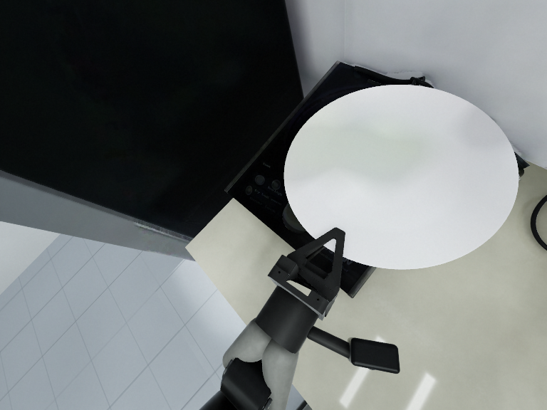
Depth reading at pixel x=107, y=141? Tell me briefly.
About 16.4 inches from the camera.
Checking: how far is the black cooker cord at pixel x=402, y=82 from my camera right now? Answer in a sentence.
I'd say 18.2 inches.
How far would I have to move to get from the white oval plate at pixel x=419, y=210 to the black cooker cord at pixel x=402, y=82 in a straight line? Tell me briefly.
About 12.7 inches apart.
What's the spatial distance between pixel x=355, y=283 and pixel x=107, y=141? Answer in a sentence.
They're about 20.0 inches apart.
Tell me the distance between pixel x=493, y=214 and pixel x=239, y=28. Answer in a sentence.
That's roughly 20.8 inches.
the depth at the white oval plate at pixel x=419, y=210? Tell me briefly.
Approximately 11.0 inches.
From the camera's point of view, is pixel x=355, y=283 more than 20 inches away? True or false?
False
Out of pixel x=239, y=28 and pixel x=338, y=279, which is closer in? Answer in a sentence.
I'd say pixel x=338, y=279.
